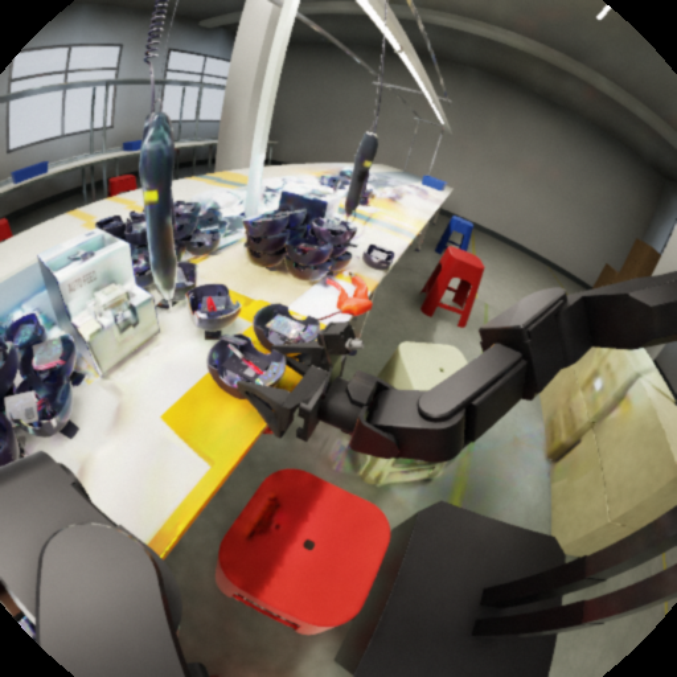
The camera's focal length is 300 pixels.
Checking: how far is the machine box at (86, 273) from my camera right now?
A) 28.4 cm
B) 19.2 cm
A) 28.4 cm
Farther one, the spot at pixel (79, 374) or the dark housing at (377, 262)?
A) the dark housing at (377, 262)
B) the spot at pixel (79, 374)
A) the dark housing at (377, 262)
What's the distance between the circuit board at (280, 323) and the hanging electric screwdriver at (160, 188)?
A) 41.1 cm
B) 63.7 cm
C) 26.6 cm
C) 26.6 cm
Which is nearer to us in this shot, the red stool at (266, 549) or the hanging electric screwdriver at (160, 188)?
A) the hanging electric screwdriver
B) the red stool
A) the hanging electric screwdriver
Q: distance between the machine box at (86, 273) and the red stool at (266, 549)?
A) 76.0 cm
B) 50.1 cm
B) 50.1 cm
